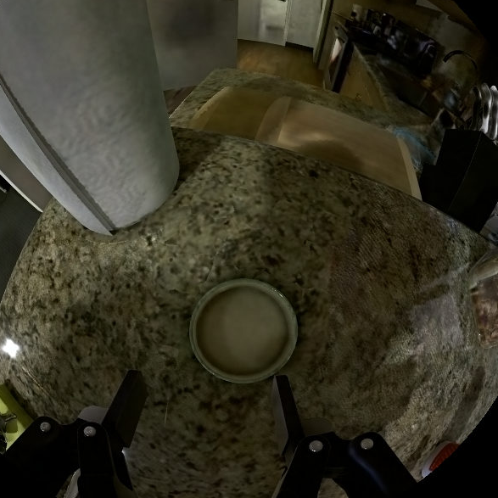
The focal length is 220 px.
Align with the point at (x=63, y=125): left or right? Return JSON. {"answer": "left"}
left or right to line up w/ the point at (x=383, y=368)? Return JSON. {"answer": "right"}
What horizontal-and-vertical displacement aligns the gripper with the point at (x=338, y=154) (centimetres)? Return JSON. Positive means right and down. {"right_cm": 21.6, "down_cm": -17.5}
